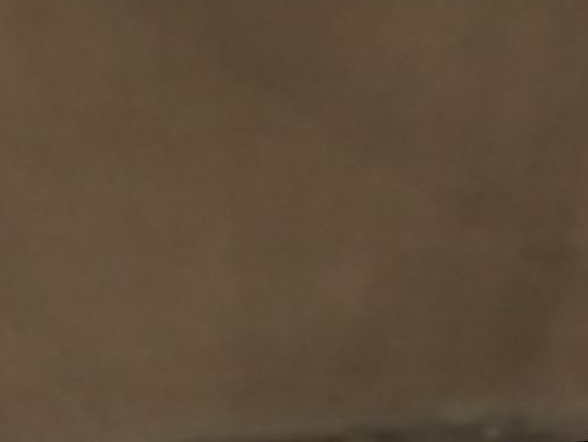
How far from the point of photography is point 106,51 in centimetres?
4.3

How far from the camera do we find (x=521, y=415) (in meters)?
0.063

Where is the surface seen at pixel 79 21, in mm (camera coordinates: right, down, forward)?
(-11, -10, 42)

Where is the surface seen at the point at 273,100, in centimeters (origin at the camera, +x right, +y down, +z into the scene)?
(-0.1, -0.7, 4.5)

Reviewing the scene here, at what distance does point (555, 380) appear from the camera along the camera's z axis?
0.061 m

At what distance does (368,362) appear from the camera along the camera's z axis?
0.190ft

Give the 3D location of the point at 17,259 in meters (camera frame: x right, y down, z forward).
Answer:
(-0.017, 0.002, 0.050)

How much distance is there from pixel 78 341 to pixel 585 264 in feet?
0.113

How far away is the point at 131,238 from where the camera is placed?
50 millimetres

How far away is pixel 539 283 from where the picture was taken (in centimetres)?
5.5

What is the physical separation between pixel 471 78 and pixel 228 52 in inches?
0.55

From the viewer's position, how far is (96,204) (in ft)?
0.157

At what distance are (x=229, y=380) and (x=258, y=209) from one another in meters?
0.015

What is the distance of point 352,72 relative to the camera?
45 millimetres

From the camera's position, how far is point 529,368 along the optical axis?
0.197 feet
